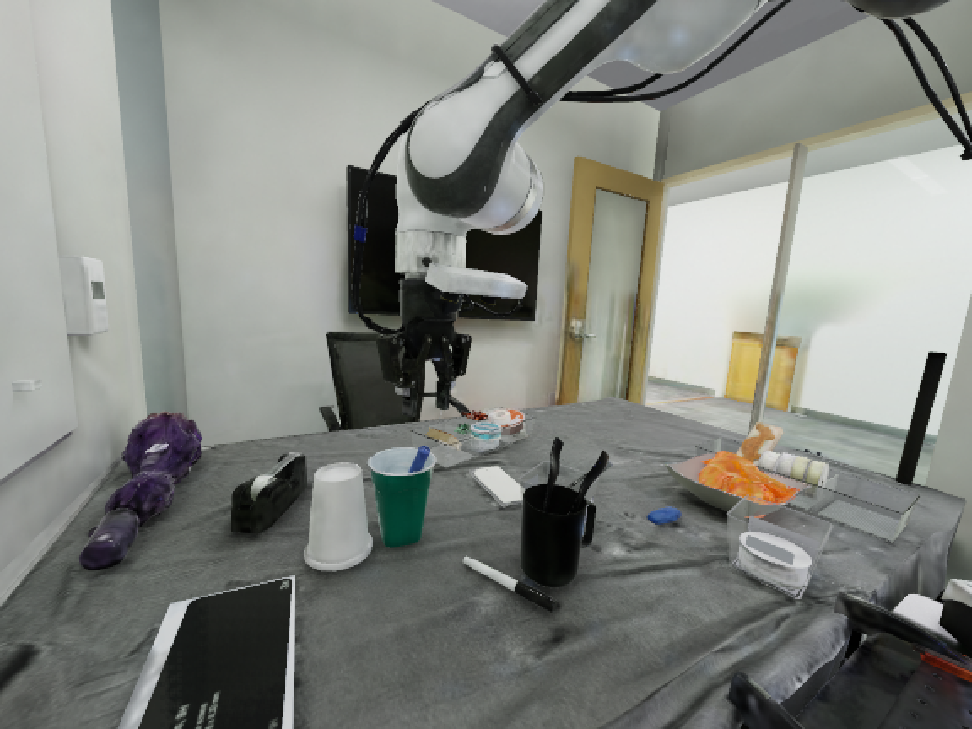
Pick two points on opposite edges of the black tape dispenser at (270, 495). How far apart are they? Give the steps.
True span ≈ 14.5 cm
Endpoints: (231, 522), (307, 470)
Span in pixels = √((307 - 231)² + (522 - 470)²) = 92 px
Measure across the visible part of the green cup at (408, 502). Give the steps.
True span ≈ 14.2 cm
Endpoints: (399, 447), (416, 543)
Span in pixels = √((416 - 399)² + (543 - 447)²) = 97 px
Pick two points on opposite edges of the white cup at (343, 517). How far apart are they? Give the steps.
True span ≈ 7.4 cm
Endpoints: (310, 513), (367, 521)
Span in pixels = √((367 - 310)² + (521 - 513)²) = 58 px
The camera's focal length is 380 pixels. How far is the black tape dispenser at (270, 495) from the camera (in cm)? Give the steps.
Distance = focal length · true span / span in pixels = 380 · 14.5 / 92 = 59.9 cm
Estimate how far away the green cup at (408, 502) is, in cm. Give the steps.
Distance = focal length · true span / span in pixels = 380 · 14.2 / 97 = 55.6 cm
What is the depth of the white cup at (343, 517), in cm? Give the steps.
Distance = focal length · true span / span in pixels = 380 · 7.4 / 58 = 48.5 cm
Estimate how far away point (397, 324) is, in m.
2.28
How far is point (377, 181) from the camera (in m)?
1.97
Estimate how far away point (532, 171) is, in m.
0.40
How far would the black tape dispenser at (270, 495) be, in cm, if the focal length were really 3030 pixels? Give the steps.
Distance = focal length · true span / span in pixels = 3030 · 14.5 / 92 = 477.6 cm
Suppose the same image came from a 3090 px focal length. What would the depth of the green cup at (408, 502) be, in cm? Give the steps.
Distance = focal length · true span / span in pixels = 3090 · 14.2 / 97 = 452.4 cm
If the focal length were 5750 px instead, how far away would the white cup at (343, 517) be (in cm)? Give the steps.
Distance = focal length · true span / span in pixels = 5750 · 7.4 / 58 = 733.6 cm
